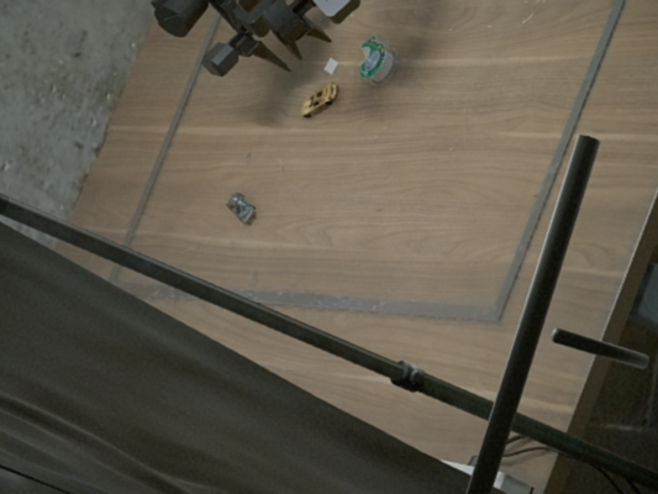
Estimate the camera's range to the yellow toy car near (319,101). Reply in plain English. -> The yellow toy car near (319,101) has a depth from the camera of 4.11 m.
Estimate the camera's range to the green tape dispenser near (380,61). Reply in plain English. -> The green tape dispenser near (380,61) has a depth from the camera of 4.00 m.
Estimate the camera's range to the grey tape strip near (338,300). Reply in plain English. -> The grey tape strip near (338,300) has a depth from the camera of 3.86 m.
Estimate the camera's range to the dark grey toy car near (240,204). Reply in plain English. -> The dark grey toy car near (240,204) has a depth from the camera of 4.17 m.
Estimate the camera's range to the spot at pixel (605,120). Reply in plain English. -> The spot at pixel (605,120) has a depth from the camera of 3.54 m.
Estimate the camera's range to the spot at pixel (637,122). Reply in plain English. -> The spot at pixel (637,122) has a depth from the camera of 3.48 m.
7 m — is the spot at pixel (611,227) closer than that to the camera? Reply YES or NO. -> YES
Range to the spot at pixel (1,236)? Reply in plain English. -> From the viewpoint of this photo, the spot at pixel (1,236) is 2.84 m away.
